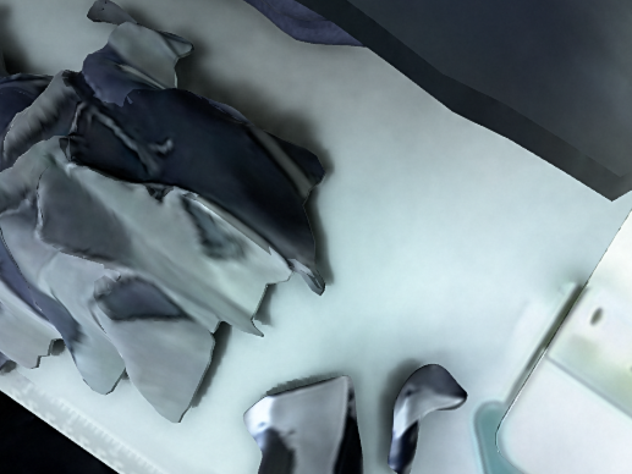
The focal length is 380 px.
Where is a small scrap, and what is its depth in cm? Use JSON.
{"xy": [434, 389], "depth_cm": 16.8}
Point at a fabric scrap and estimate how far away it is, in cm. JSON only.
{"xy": [303, 442], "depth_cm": 17.4}
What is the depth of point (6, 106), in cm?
15.4
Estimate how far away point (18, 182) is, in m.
0.132
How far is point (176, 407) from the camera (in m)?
0.163
